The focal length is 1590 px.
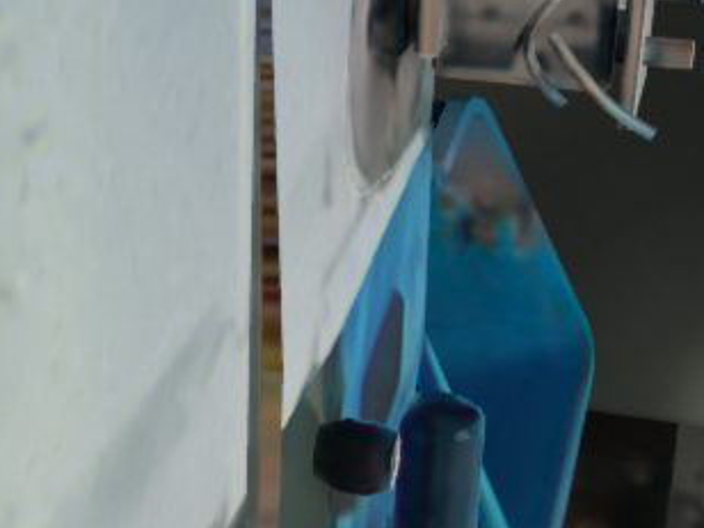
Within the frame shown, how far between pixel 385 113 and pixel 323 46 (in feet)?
0.622

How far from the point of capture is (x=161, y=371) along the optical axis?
1.969 feet

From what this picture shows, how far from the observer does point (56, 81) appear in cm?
46.5

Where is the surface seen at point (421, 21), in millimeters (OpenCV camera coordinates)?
(40, -140, 919)

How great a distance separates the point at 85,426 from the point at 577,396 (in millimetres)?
1375

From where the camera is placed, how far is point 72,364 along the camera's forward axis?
0.505m

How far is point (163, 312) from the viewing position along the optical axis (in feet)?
1.951

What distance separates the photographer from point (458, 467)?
1329 millimetres

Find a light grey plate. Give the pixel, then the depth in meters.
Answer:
[264,510], 0.086 meters

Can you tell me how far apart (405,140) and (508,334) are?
81.3 cm

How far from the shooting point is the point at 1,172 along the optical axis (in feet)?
1.424

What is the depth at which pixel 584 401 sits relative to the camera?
184.9 cm

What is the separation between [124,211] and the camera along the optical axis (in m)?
0.538

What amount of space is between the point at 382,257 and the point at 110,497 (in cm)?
61.3

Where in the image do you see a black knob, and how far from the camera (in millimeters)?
[353,465], 987 millimeters

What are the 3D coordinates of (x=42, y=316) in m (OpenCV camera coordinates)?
(-0.093, 0.016, 0.475)
